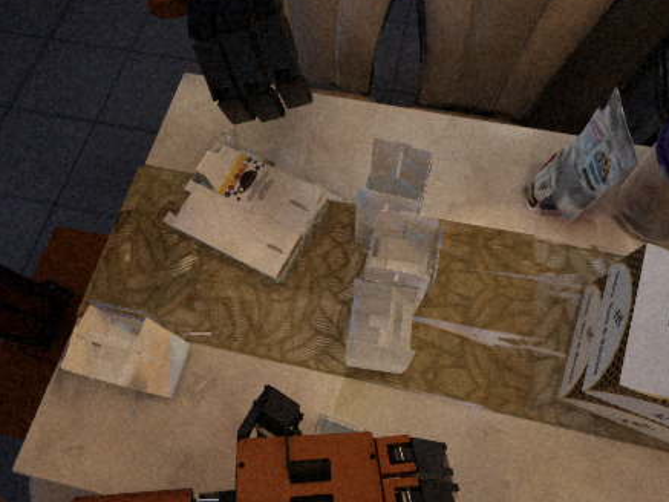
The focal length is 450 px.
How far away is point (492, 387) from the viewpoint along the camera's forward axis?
2.588 ft

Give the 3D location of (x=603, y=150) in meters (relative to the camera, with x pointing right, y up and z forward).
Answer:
(0.466, 0.173, 0.777)

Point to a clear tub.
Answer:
(646, 185)

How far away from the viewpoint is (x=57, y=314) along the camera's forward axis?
1219 millimetres

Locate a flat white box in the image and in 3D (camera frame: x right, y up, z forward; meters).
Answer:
(251,199), at (-0.165, 0.101, 0.904)

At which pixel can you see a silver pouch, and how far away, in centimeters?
[580,176], 82.9 centimeters

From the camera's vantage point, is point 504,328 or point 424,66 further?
point 424,66

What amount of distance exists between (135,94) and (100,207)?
55.0 centimetres

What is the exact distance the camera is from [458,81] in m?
1.24

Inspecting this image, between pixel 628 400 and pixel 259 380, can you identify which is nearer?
pixel 628 400

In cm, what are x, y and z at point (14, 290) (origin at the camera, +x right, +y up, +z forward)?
(-77.0, -9.5, 109.7)

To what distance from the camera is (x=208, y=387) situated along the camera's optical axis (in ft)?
2.65

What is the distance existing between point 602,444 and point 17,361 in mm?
1395

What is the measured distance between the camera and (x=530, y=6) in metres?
1.01

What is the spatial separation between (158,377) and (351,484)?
1.495ft

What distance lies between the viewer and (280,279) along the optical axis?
2.816 feet

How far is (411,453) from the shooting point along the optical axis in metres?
0.41

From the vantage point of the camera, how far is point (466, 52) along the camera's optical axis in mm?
1159

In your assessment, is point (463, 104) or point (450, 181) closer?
point (450, 181)

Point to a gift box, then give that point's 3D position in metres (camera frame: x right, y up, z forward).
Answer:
(378, 340), at (0.082, -0.165, 0.825)

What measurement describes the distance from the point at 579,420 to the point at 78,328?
2.672ft
